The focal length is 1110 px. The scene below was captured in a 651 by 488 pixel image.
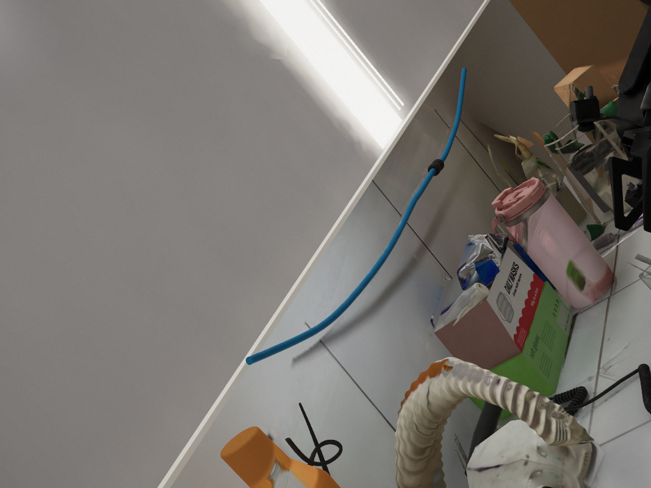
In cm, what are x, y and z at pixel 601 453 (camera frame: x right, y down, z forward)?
(34.8, 26.4, 140.2)

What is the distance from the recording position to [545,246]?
5.876 feet

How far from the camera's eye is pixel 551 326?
1.741 meters

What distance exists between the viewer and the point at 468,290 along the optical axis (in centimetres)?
164.7

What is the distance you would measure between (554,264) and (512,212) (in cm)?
11.1

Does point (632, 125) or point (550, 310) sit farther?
point (550, 310)

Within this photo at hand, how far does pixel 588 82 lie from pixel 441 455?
3.179 feet

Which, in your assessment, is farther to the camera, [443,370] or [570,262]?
[570,262]

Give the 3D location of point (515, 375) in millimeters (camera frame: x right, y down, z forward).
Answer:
(282, 196, 1654)

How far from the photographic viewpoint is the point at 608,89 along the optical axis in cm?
202.9

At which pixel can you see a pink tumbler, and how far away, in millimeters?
[585, 268], 1799 millimeters

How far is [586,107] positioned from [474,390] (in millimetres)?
326

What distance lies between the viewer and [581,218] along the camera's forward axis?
2.181 meters

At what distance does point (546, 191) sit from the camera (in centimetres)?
179.4

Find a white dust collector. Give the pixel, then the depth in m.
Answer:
(551, 423), 1.166 m

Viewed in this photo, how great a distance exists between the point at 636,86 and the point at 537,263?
0.333 metres

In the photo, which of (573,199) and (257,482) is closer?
(257,482)

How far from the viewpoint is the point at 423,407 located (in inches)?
49.55

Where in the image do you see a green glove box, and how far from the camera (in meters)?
[544, 337], 1.707 meters

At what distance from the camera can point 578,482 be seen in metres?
1.366
